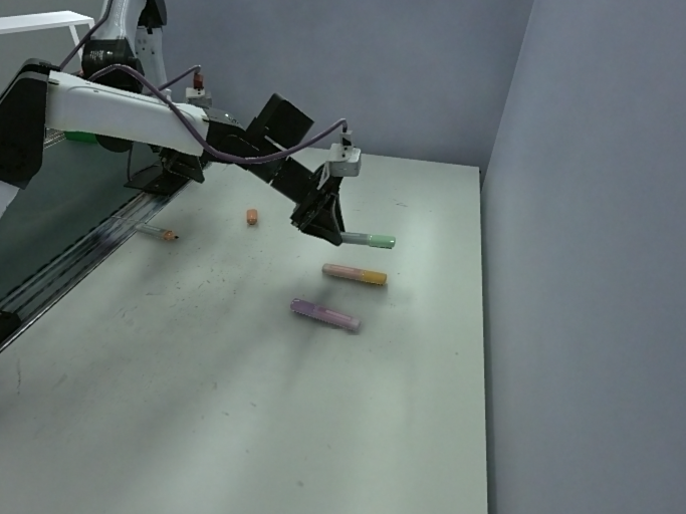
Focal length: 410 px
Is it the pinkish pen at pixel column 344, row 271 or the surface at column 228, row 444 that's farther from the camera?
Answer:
pinkish pen at pixel column 344, row 271
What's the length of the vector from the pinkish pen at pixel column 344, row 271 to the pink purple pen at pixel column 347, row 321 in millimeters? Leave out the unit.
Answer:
120
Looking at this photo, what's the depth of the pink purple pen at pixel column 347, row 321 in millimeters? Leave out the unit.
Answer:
663
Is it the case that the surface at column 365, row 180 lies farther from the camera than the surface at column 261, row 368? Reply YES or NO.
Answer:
YES.
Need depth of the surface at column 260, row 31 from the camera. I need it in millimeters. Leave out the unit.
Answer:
1073
